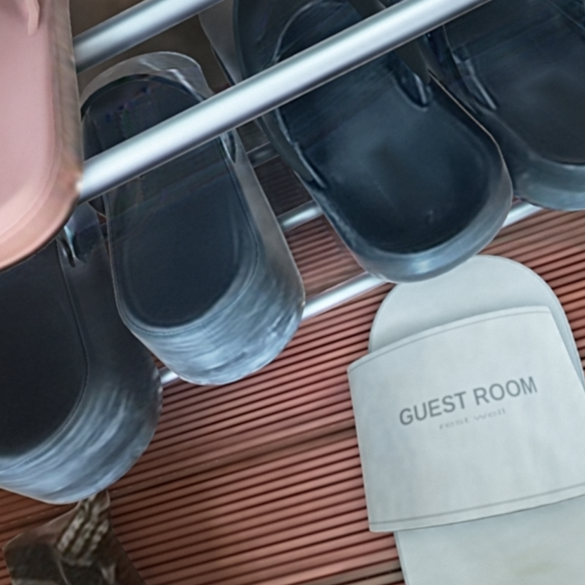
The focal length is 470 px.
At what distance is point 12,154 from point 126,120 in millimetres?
210

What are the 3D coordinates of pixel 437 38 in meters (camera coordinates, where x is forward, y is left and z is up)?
(0.258, -0.079, 0.138)

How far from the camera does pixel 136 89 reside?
13.17 inches

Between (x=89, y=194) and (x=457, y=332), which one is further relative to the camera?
(x=457, y=332)

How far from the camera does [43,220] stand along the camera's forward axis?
0.408 feet

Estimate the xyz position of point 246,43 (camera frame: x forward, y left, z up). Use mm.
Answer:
(336, 32, 174)

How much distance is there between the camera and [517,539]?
22.7 centimetres

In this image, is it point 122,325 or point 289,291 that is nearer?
point 289,291

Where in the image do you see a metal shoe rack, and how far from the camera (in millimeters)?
[380, 29], 136 millimeters

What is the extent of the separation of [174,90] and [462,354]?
0.249m

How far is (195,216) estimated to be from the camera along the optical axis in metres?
0.250

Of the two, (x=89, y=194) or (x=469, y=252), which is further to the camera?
(x=469, y=252)

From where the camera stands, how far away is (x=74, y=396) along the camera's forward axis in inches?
8.51

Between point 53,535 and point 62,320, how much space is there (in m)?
0.136

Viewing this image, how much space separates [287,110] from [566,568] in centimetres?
29.0

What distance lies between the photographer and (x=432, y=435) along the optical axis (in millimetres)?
223

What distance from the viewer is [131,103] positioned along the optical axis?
329 millimetres

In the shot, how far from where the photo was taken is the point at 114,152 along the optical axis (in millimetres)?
143
